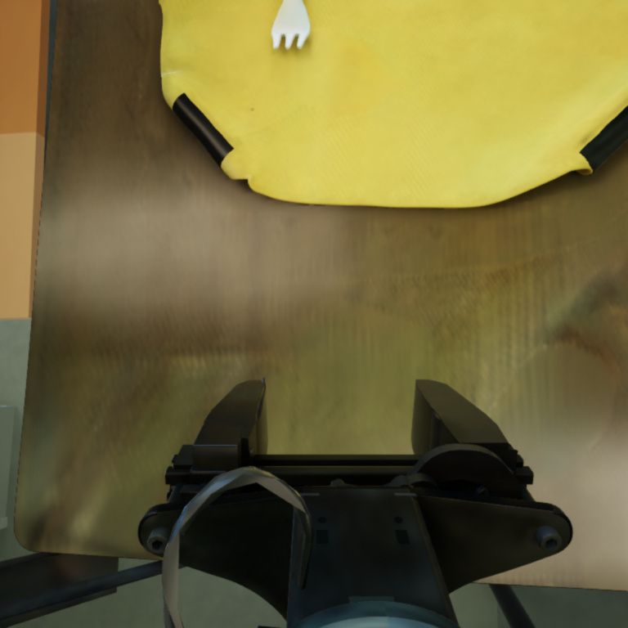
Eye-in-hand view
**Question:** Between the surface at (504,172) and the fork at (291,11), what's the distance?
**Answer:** 15.5 cm

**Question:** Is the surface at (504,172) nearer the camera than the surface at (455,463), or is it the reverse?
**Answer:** The surface at (455,463)

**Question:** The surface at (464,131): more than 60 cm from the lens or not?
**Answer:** No

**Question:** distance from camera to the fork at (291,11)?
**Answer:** 28.8 cm

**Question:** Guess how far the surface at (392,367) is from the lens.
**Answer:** 26.1 cm

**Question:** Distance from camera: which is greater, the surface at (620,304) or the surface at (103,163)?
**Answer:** The surface at (103,163)

